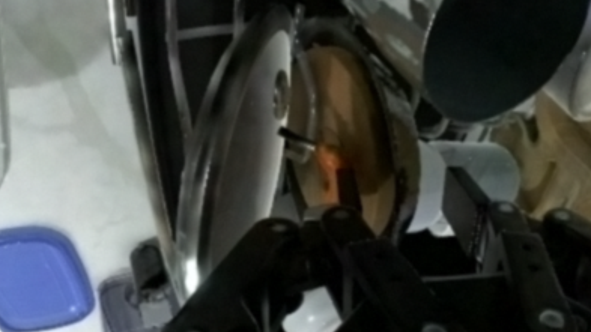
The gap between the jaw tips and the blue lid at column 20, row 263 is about 319mm.
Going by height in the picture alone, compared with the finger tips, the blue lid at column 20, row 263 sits lower.
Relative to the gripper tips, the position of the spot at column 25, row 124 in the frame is higher.
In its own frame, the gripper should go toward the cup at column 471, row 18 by 30mm right and 72mm up.
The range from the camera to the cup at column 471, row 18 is 150mm.
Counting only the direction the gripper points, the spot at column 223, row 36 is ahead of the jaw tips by 101mm.
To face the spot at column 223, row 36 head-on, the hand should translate 87mm left and 60mm up.
